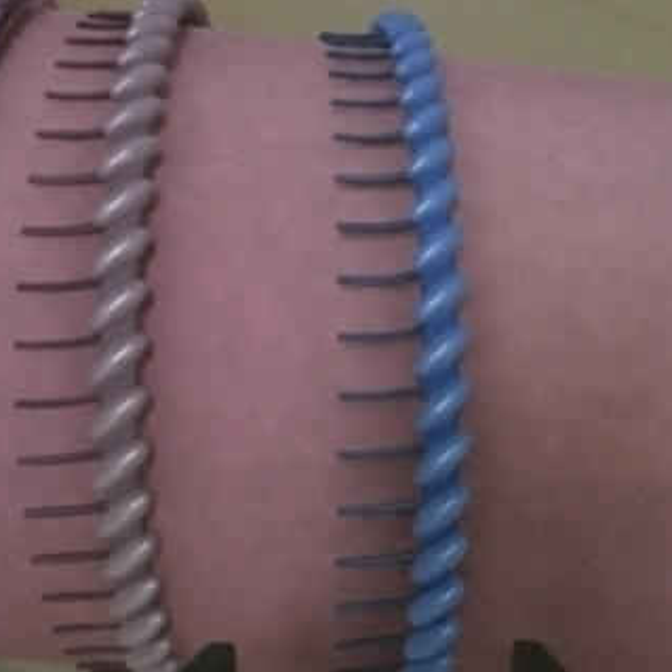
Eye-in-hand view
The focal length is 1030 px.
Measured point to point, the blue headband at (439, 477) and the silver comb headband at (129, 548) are 4.3 cm apart.
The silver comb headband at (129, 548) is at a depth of 14.7 cm.
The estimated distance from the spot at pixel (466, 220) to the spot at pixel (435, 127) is 1.4 cm.
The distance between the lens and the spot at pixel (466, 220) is 14.5 cm.
